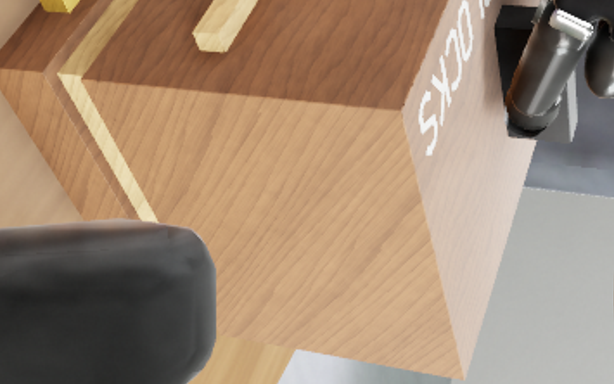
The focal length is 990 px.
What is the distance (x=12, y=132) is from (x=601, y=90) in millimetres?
190

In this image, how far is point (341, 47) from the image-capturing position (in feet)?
0.94

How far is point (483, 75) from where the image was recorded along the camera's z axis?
1.101 ft

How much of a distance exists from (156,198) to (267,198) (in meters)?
0.04

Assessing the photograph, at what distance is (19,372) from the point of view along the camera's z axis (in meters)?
0.07

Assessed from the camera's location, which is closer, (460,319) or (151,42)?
(151,42)

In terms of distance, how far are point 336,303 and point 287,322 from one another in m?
0.03

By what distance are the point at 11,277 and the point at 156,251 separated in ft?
0.04

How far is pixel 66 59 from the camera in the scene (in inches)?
12.58

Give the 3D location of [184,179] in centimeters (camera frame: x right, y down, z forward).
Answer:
(-3.9, -0.4, 32.6)

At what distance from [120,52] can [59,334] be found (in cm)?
24.6

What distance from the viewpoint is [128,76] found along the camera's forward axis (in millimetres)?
300

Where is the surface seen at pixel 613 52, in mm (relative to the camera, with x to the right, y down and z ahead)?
(90, -41, 282)

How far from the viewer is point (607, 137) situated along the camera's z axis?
1200 mm

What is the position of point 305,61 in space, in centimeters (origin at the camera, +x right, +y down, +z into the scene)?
(0.0, -3.8, 28.6)

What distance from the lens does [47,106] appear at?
0.32 metres

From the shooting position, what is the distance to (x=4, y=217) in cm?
33.7

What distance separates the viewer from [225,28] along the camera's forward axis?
0.29 meters

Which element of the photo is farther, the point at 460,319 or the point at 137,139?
the point at 460,319
